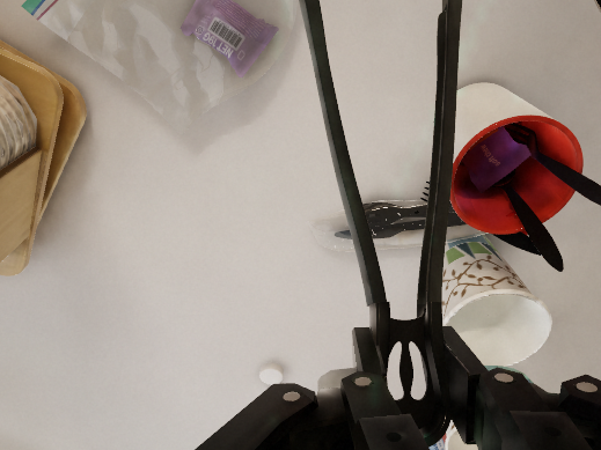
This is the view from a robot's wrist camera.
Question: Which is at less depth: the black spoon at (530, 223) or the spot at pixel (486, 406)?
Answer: the spot at pixel (486, 406)

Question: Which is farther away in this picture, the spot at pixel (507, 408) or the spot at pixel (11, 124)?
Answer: the spot at pixel (11, 124)

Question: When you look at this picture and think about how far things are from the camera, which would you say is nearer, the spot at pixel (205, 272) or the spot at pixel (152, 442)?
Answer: the spot at pixel (205, 272)

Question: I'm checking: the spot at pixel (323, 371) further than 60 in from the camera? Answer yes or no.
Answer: no

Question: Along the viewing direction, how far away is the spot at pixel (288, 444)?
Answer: 4.3 in

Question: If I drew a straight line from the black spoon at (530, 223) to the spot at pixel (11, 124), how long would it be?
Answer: 15.2 in

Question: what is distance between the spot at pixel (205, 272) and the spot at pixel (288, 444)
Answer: 15.8 in

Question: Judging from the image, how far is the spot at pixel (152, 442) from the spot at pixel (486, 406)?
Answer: 25.6 in

